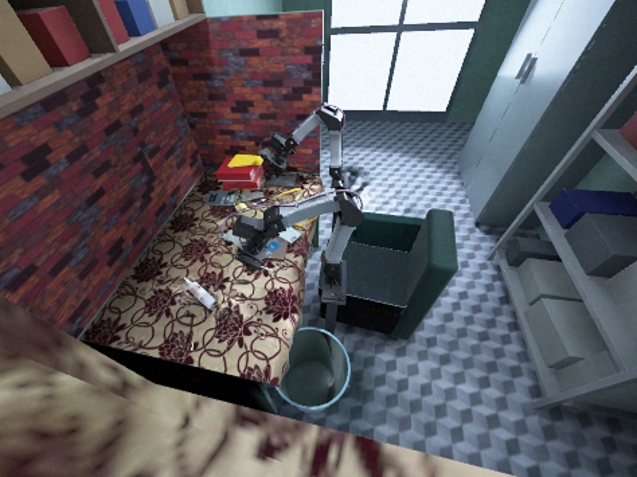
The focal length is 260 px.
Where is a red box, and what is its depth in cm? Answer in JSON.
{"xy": [230, 176], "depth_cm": 155.7}
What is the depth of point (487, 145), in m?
2.105
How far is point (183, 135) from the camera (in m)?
1.526
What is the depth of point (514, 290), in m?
1.648
